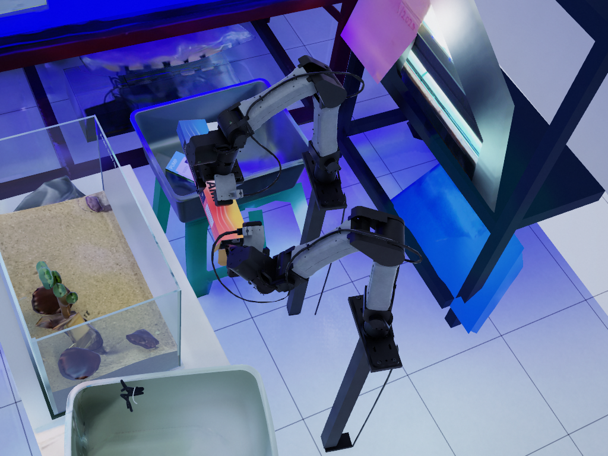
The camera sees the point at 151,109 at a depth of 2.45 m.
Measured point to point, the point at 54,265 and the small ornament at pixel 45,272 are 0.26 m apart.
Depth-wise, of the point at 104,395 and the point at 224,269, the nearer is the point at 104,395.
Measured point to point, the point at 224,269 and the point at 78,404 are 1.17 m apart.
